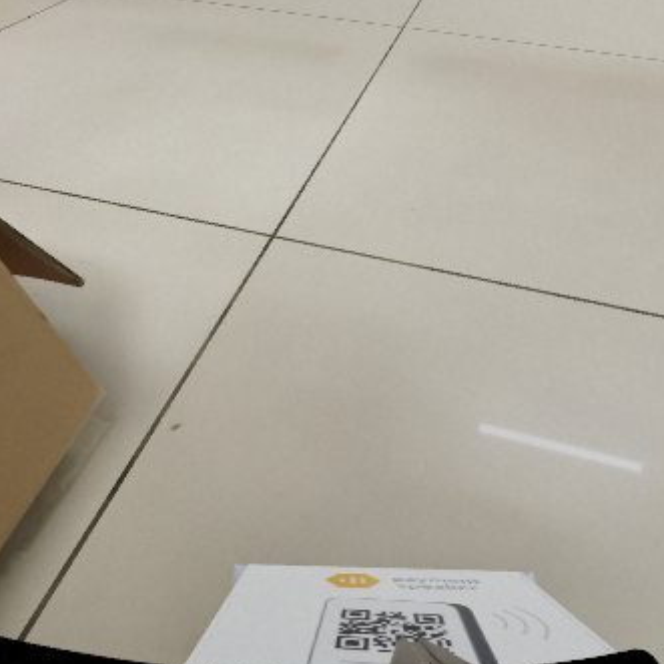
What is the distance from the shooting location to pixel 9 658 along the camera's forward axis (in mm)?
15

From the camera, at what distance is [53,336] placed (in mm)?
310

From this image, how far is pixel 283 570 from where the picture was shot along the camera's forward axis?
0.228m

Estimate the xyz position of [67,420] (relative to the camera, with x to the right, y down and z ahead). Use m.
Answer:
(-0.150, 0.049, 0.318)

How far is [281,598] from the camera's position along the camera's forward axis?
0.631 feet

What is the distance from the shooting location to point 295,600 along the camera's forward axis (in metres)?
0.191

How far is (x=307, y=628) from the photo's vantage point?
16.5 cm

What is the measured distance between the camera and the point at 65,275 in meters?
0.367

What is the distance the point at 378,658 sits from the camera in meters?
0.145

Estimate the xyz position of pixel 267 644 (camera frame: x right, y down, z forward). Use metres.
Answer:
(-0.017, 0.085, 0.153)

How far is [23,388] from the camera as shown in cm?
29.3
